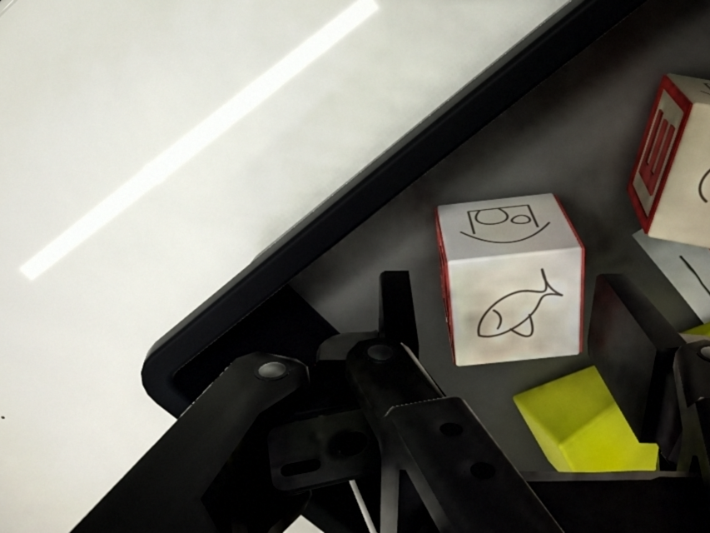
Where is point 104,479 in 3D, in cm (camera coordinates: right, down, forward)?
(-8.1, 6.9, 23.6)

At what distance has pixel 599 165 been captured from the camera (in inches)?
6.95

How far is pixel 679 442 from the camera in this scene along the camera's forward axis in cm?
12.9

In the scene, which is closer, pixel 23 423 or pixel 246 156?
pixel 246 156

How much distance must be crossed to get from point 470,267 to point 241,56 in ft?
0.233

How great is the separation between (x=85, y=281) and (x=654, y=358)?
144 millimetres

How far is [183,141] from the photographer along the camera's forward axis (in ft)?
0.582

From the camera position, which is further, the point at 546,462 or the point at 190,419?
the point at 546,462

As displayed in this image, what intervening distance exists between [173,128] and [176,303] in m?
0.051

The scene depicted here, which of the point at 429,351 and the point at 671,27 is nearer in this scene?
the point at 671,27

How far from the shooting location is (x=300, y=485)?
12.3 cm

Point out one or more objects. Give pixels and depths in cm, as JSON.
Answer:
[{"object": "block", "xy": [538, 284], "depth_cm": 16.0}]

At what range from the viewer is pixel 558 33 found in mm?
112

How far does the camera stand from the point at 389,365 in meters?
0.122

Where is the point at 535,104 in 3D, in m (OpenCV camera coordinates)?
(0.042, -0.038, 0.169)

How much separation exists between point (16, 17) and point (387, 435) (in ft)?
0.418

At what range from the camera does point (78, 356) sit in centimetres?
21.1

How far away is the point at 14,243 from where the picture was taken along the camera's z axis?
0.192 meters
